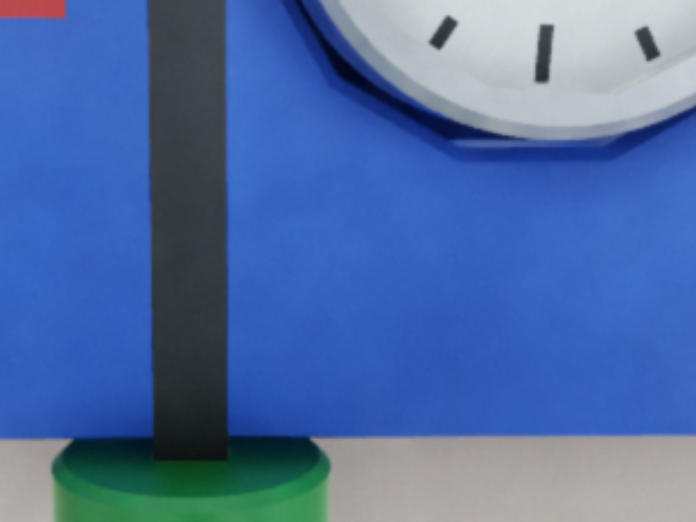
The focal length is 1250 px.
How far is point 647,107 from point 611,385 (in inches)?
1.05

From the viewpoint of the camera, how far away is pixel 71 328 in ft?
0.36

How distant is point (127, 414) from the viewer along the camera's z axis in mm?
112

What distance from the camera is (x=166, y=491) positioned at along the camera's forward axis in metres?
0.11

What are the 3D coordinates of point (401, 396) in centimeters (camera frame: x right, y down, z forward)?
(0.5, 1.2, 11.5)

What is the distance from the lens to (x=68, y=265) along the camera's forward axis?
0.359 feet

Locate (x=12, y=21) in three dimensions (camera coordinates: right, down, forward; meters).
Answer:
(-0.029, -0.021, 0.105)

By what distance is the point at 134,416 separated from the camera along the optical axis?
0.369ft

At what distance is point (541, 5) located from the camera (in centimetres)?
10.6

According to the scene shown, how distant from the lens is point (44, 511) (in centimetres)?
15.9

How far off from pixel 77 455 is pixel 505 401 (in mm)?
39

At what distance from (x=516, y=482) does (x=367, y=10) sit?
0.273ft

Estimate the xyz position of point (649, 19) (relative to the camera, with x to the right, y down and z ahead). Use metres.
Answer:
(0.025, -0.020, 0.107)

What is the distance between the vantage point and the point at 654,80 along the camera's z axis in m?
0.10

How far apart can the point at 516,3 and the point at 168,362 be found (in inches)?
1.70

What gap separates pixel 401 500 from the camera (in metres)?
0.16
